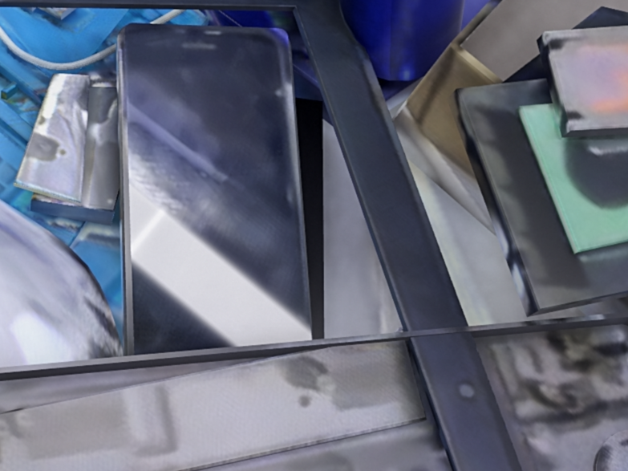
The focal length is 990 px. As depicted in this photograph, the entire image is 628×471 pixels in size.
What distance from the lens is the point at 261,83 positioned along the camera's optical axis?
0.371 meters

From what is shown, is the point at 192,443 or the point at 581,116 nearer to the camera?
the point at 192,443

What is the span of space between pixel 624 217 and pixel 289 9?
14.9 cm

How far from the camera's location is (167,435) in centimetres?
28.6

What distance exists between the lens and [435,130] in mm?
390

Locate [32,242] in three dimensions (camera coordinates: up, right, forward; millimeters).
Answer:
(-2, -95, 332)

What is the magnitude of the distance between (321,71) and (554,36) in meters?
0.087

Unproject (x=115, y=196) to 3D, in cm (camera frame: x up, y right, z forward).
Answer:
(1.4, -7.2, 35.6)

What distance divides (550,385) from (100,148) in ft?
0.594

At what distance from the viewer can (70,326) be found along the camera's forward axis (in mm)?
326

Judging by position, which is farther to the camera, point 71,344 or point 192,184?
point 192,184

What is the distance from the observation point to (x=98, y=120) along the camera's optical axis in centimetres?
36.6

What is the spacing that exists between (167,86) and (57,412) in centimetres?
13.5

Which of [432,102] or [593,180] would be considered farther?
[432,102]

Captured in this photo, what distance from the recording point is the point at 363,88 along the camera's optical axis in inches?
14.82

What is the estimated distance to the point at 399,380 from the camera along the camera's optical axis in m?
0.323

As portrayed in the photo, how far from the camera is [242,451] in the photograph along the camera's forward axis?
29.2 cm
